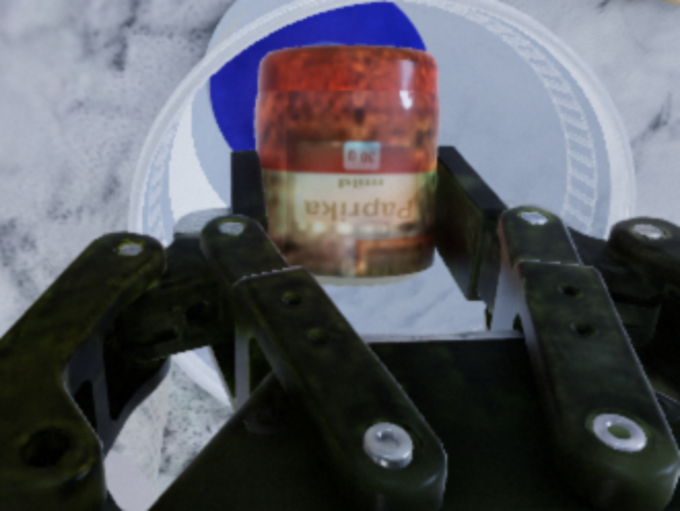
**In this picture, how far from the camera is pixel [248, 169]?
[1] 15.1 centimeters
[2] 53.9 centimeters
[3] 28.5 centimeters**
1

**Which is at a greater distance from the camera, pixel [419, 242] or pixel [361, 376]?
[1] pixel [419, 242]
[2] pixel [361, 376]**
1

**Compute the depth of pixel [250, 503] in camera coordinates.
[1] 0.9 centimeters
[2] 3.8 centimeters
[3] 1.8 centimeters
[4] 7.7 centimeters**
4

